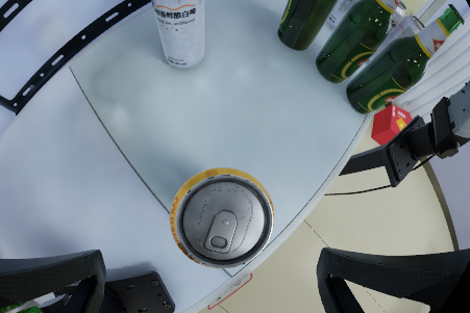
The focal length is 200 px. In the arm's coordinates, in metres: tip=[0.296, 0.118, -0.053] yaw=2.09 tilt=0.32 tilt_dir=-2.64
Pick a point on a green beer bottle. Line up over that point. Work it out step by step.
Green beer bottle: pixel (387, 73)
Spot straight below the gripper: (208, 250)
Gap right in the picture ~ 0.262 m
Gap up in the picture ~ 0.178 m
Picture right, in the arm's axes = (cos(yaw), sin(yaw)) = (cos(2.09), sin(2.09)) = (-0.496, 0.868)
Picture up, in the arm's axes = (-sin(yaw), cos(yaw)) = (-0.868, -0.496)
Move = gap right * picture right + gap up * picture up = 0.262 * (-0.496, 0.868) + 0.178 * (-0.868, -0.496) = (-0.284, 0.139) m
New position = tip + move = (0.296, 0.118) + (-0.284, 0.139) = (0.012, 0.257) m
Distance to move = sqrt((-0.284)**2 + 0.139**2) = 0.316 m
Lined up before the move (within 0.02 m)? 0.316 >= 0.02, so no
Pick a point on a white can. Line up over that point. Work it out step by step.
White can: pixel (178, 1)
Spot straight below the gripper: (208, 250)
Gap right in the picture ~ -0.032 m
Gap up in the picture ~ 0.226 m
Picture right, in the arm's axes = (cos(yaw), sin(yaw)) = (cos(2.09), sin(2.09)) = (-0.496, 0.868)
Picture up, in the arm's axes = (-sin(yaw), cos(yaw)) = (-0.868, -0.496)
Move = gap right * picture right + gap up * picture up = -0.032 * (-0.496, 0.868) + 0.226 * (-0.868, -0.496) = (-0.180, -0.140) m
New position = tip + move = (0.296, 0.118) + (-0.180, -0.140) = (0.116, -0.022) m
Distance to move = sqrt((-0.180)**2 + (-0.140)**2) = 0.228 m
Lined up before the move (within 0.02 m)? 0.228 >= 0.02, so no
